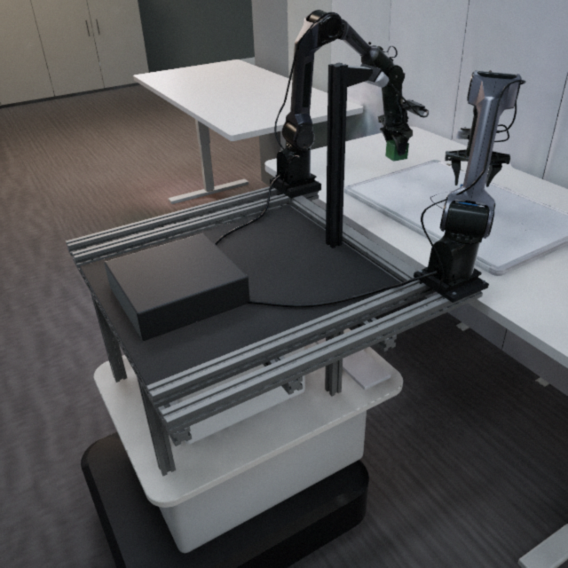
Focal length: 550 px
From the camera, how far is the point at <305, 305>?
Approximately 1.16 metres
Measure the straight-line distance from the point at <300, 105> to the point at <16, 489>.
Approximately 1.45 metres
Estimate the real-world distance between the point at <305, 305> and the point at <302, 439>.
Approximately 0.33 metres
